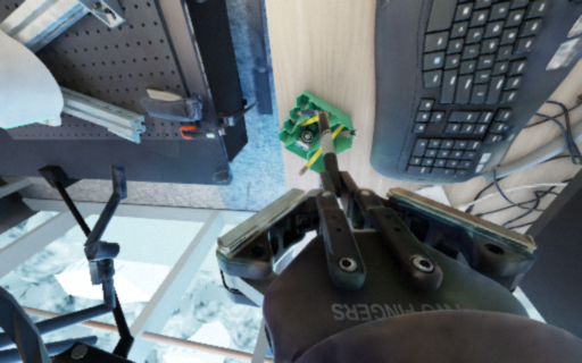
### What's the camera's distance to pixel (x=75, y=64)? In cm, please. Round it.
42 centimeters, roughly.

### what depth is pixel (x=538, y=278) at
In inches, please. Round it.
Maybe 14 inches.

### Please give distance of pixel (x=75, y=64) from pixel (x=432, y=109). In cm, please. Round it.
About 71 centimeters apart.

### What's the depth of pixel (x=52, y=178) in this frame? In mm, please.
It's 627 millimeters away.

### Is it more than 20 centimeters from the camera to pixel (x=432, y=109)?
yes

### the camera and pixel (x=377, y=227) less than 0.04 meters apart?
no

